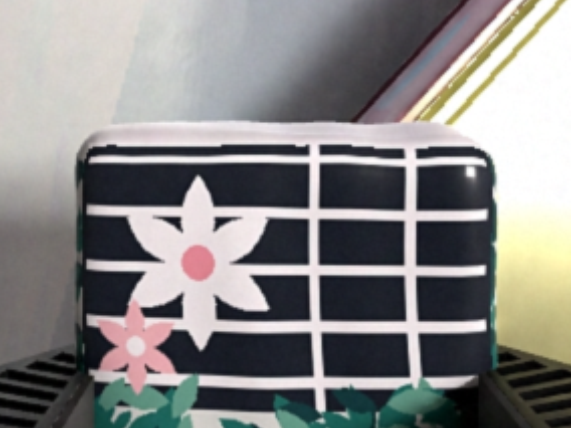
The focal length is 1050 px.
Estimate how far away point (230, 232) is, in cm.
12.6
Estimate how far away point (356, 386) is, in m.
0.127
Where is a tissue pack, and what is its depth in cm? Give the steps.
Position in the image: (344, 280)
Opposite edges: (74, 343), (496, 343)
Size in the image = 496 − 74 = 422 px
Physical size ≈ 5.1 cm
Distance from the camera = focal length × physical size / size in the image = 1050 × 5.1 / 422 = 12.7 cm
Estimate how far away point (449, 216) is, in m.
0.127
